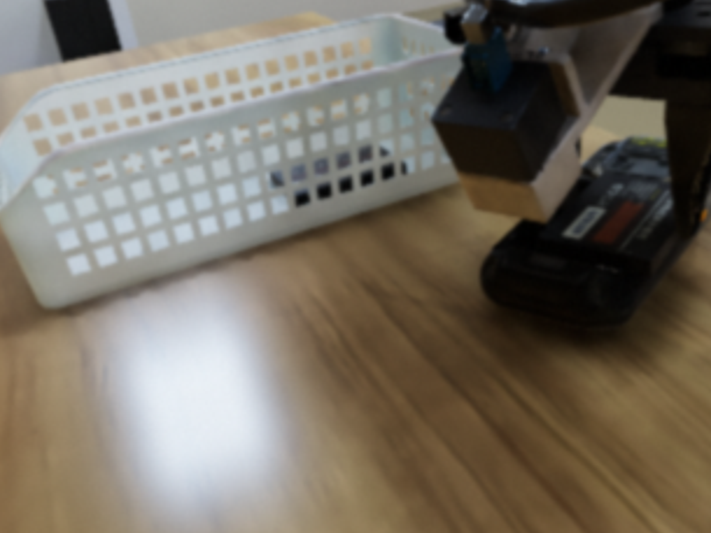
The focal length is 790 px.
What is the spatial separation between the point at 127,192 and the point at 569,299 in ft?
0.693

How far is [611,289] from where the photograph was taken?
30.5cm

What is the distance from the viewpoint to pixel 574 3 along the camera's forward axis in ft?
0.648

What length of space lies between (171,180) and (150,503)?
0.263m

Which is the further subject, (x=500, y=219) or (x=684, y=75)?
(x=500, y=219)

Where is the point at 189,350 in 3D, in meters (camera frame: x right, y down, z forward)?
(-0.071, 0.036, 0.353)

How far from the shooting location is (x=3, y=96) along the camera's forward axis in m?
0.810

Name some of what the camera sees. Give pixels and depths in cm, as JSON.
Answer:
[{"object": "white plastic basket", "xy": [92, 233], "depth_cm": 47.1}]

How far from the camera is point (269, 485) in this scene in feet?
0.898

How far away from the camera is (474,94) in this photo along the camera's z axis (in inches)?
9.32

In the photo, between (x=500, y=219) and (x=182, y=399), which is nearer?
(x=182, y=399)

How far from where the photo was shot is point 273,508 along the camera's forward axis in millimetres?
264

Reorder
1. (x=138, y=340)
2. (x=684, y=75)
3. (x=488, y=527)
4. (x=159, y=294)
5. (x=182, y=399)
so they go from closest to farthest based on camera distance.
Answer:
(x=488, y=527) < (x=684, y=75) < (x=182, y=399) < (x=138, y=340) < (x=159, y=294)

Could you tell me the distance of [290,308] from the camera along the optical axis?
37.0cm

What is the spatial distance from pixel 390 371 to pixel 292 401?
0.039 metres

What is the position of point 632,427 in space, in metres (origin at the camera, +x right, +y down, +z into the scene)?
(0.094, 0.054, 0.267)

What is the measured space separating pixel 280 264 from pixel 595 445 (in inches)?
7.74

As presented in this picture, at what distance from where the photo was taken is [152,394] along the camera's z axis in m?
0.329
